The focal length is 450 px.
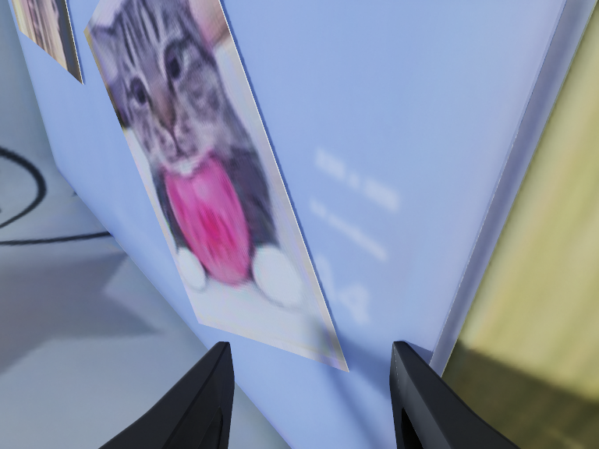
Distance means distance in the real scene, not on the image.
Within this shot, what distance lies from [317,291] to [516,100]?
0.073 meters

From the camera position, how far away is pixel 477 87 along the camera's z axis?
0.070m

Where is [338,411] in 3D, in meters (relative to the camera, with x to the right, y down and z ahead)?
(0.012, 0.059, 0.141)

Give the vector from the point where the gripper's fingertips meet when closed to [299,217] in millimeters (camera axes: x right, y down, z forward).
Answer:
(-3, -35, 10)

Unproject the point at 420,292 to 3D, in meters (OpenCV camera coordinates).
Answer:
(0.026, 0.015, 0.095)

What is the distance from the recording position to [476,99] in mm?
71

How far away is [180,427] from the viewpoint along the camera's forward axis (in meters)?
0.071

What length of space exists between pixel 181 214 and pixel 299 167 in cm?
8.5

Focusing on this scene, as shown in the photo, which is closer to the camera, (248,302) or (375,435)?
(375,435)

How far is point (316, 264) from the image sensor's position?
0.399 feet

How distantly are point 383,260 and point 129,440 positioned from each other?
2.40 inches

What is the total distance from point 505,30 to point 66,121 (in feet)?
0.898

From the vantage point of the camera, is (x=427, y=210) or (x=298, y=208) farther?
(x=298, y=208)

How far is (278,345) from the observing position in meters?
0.156

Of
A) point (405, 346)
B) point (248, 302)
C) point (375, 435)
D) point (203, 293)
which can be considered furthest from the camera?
point (203, 293)

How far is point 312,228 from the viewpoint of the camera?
0.384 feet

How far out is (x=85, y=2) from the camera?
18.3 centimetres

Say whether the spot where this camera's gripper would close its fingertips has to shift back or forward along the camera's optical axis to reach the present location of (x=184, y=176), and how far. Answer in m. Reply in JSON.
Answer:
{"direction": "forward", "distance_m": 0.057}

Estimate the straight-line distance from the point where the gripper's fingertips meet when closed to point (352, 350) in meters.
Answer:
0.018

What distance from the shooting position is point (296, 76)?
101 millimetres

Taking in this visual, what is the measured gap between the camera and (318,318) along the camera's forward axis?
0.128 meters

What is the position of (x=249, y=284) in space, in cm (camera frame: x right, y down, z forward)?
(-1.8, 2.1, 15.6)

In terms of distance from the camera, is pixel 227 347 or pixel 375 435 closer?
pixel 227 347

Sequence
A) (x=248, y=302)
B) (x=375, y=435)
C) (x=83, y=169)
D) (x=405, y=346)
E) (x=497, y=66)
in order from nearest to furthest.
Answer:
(x=497, y=66) < (x=405, y=346) < (x=375, y=435) < (x=248, y=302) < (x=83, y=169)

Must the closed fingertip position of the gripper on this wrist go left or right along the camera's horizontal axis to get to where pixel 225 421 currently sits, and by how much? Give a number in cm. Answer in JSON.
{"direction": "left", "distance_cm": 2.0}

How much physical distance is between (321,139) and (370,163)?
0.015m

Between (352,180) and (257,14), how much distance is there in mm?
45
